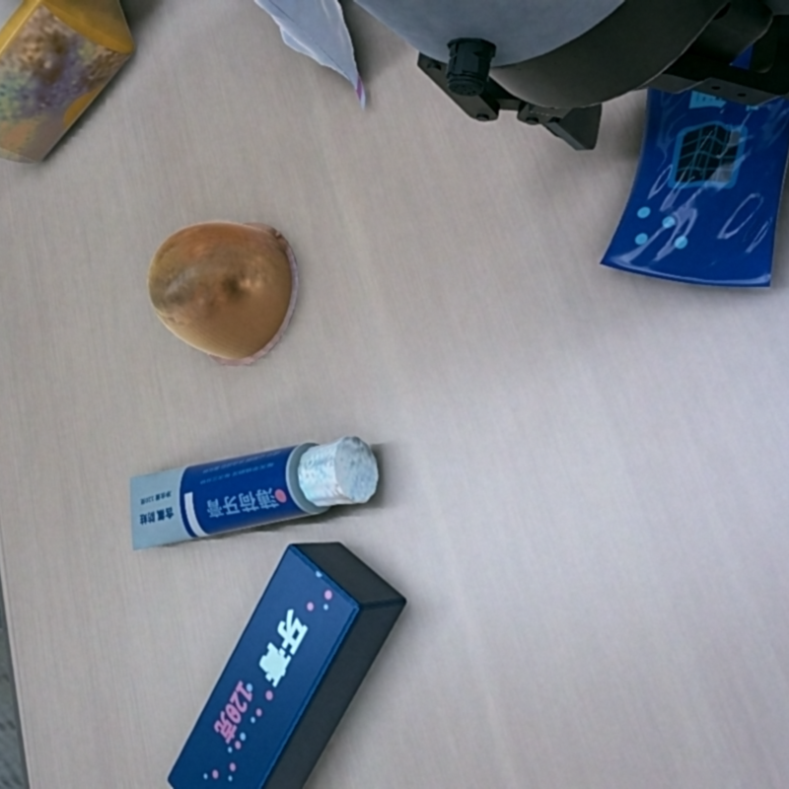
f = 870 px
The golden-brown dome measures 0.079 m across.
In the real scene, the golden-brown dome located at <236, 267> and the dark blue toothpaste box located at <247, 712> are separated by 0.219 m, point to point.
